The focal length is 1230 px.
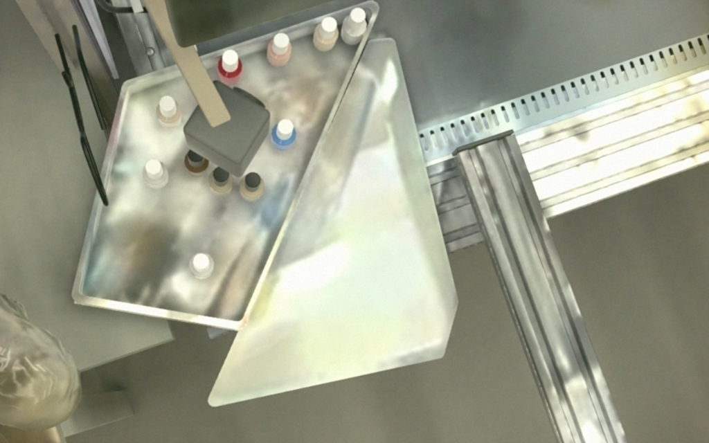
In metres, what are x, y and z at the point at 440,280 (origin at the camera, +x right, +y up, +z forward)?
(0.084, -0.058, 1.217)

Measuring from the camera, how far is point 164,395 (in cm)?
193.3

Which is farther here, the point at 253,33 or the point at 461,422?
the point at 461,422

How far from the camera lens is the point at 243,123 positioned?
0.87 m

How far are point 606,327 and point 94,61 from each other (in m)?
1.09

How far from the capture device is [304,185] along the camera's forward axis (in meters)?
1.22

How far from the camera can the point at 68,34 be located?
1138 mm

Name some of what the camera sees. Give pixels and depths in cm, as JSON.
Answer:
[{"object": "polish bottle", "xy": [351, 37], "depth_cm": 120.9}]

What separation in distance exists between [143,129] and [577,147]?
1.430 feet

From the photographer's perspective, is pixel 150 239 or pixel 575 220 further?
pixel 575 220

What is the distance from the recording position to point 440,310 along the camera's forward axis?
121.3 centimetres

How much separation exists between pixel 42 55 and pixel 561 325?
1.879 ft

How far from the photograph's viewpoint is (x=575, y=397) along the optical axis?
1188 millimetres

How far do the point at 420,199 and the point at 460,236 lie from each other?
58mm

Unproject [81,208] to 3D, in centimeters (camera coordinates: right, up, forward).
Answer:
(-26.5, 1.3, 120.0)

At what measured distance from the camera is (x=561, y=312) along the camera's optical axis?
47.48 inches

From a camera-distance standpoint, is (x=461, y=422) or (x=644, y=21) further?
(x=461, y=422)

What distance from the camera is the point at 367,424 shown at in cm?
195.3
